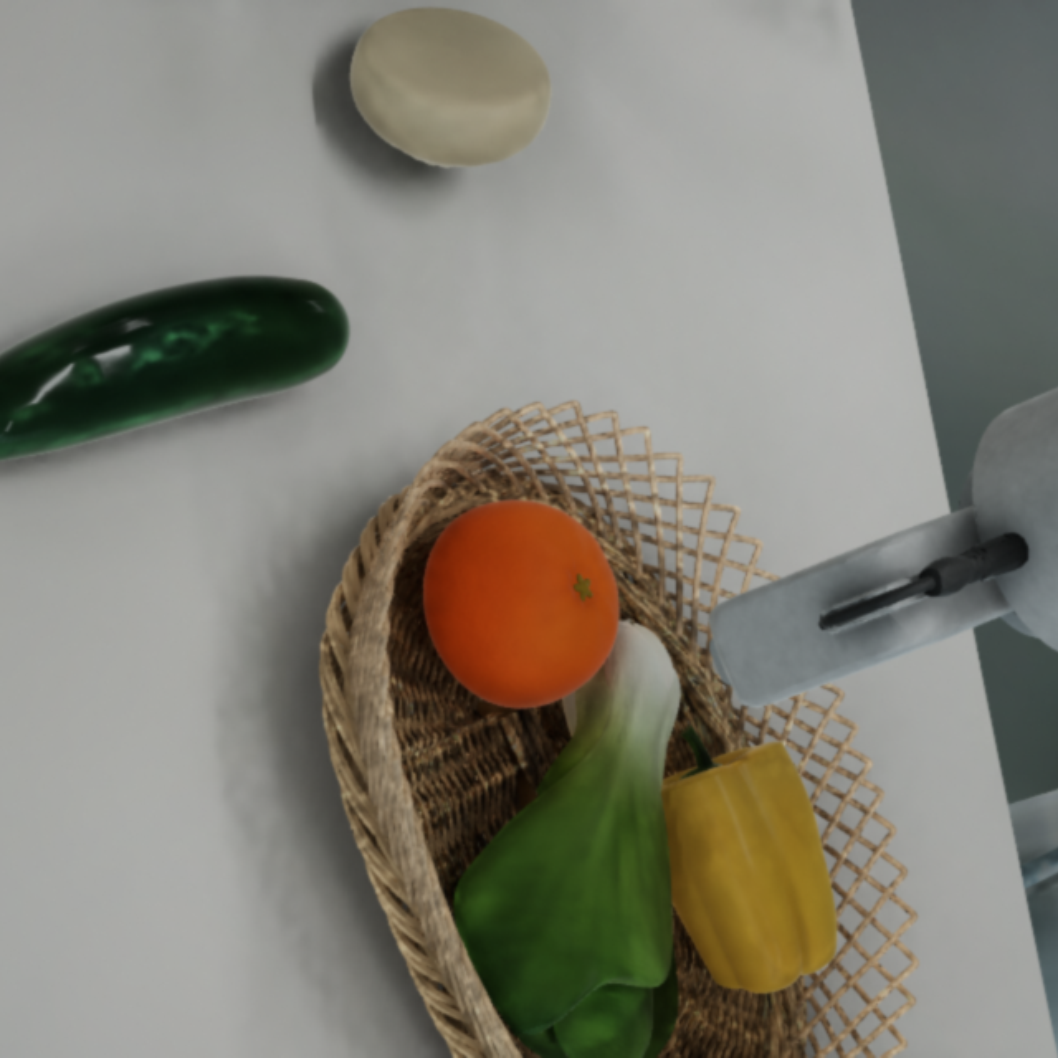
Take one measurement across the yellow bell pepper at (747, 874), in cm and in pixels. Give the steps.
Real span ≈ 9.6 cm
Opposite edges: (721, 755), (773, 991)
Span in the image = √((773 − 721)² + (991 − 755)²) = 242 px
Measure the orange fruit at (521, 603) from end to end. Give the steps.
Real span ≈ 7.7 cm
Opposite edges: (473, 507), (567, 695)
Span in the image = √((567 − 473)² + (695 − 507)²) = 210 px
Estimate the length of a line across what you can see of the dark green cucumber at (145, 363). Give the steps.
Real span ≈ 4.5 cm
Opposite edges: (128, 297), (161, 423)
Span in the image = √((161 − 128)² + (423 − 297)²) = 130 px
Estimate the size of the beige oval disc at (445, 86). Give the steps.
Real span ≈ 7.8 cm
Opposite edges: (350, 86), (550, 86)
Span in the image = 550 − 350 = 200 px
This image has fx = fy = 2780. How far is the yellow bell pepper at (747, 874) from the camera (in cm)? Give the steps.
Depth = focal length × real span ÷ span in the image = 2780 × 9.6 ÷ 242 = 110.3 cm
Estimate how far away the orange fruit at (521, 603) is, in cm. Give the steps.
Depth = focal length × real span ÷ span in the image = 2780 × 7.7 ÷ 210 = 101.9 cm
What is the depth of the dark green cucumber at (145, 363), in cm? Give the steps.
Depth = focal length × real span ÷ span in the image = 2780 × 4.5 ÷ 130 = 96.2 cm
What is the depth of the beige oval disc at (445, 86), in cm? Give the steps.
Depth = focal length × real span ÷ span in the image = 2780 × 7.8 ÷ 200 = 108.4 cm
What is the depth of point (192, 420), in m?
1.003
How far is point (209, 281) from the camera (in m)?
0.986
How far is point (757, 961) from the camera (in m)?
1.057
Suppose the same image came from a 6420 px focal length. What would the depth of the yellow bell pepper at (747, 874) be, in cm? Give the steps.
Depth = focal length × real span ÷ span in the image = 6420 × 9.6 ÷ 242 = 254.7 cm
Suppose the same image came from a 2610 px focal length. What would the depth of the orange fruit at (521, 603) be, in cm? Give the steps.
Depth = focal length × real span ÷ span in the image = 2610 × 7.7 ÷ 210 = 95.7 cm
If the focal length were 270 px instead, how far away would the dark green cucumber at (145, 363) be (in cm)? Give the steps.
Depth = focal length × real span ÷ span in the image = 270 × 4.5 ÷ 130 = 9.3 cm
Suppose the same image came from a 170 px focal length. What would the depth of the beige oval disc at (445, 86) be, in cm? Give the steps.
Depth = focal length × real span ÷ span in the image = 170 × 7.8 ÷ 200 = 6.6 cm
